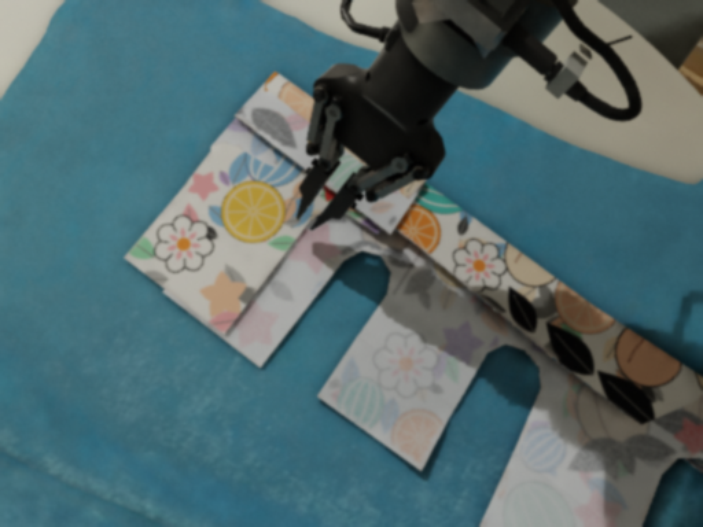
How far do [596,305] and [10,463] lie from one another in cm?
44.7

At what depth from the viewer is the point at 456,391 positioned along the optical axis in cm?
49.5

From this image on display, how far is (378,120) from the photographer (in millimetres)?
402

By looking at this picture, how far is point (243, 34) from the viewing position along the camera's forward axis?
0.548m

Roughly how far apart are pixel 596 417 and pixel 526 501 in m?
0.080

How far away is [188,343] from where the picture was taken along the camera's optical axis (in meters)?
0.494

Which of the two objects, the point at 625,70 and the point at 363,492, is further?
the point at 363,492

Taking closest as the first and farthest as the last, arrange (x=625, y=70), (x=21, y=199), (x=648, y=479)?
1. (x=625, y=70)
2. (x=648, y=479)
3. (x=21, y=199)

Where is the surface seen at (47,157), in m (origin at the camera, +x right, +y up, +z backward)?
(-0.239, 0.084, -0.517)

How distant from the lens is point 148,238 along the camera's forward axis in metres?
0.505

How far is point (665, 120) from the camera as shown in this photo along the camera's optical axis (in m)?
0.567

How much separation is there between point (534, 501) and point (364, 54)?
37.4 cm

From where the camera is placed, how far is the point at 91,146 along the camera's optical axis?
0.521 metres

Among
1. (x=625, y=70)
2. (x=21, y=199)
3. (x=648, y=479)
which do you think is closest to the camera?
(x=625, y=70)

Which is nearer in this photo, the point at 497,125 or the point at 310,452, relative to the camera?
the point at 310,452

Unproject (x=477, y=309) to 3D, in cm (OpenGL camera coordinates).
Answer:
(9.7, -3.6, -50.9)

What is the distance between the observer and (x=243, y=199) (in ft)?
1.686

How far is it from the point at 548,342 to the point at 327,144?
0.228 meters

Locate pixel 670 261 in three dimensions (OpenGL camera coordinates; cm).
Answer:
(25.8, 0.2, -53.1)

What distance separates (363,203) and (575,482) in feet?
0.837

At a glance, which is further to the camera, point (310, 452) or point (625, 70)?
point (310, 452)

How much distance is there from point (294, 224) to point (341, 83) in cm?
14.3

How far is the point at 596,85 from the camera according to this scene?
22.42 inches
